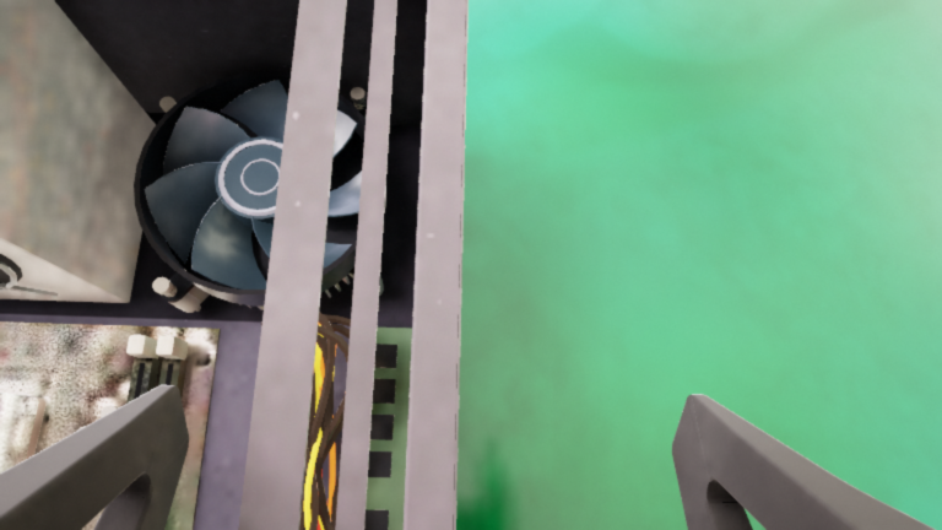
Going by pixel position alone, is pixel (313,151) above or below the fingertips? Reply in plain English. In the image, pixel (313,151) is above the fingertips.
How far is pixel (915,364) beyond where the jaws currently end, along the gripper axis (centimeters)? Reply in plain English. Something like 15.1 cm.
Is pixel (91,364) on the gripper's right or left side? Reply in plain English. Should be left.
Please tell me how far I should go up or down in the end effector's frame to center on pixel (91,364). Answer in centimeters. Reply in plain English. The gripper's vertical error to pixel (91,364), expressed in its own frame, is 8.2 cm down.
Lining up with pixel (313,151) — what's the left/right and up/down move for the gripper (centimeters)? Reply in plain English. Move the gripper 2.5 cm to the left and 3.6 cm up.
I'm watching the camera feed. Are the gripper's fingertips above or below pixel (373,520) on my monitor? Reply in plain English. In the image, the gripper's fingertips are above pixel (373,520).
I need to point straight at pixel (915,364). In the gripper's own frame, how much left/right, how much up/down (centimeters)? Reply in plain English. Aligning the claw with pixel (915,364) in the gripper frame takes 23.0 cm to the right and 11.7 cm down.
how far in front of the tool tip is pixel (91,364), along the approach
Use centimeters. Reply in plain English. Looks like 12.0 cm.
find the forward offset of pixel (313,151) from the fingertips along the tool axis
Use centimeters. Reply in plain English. 3.9 cm forward.
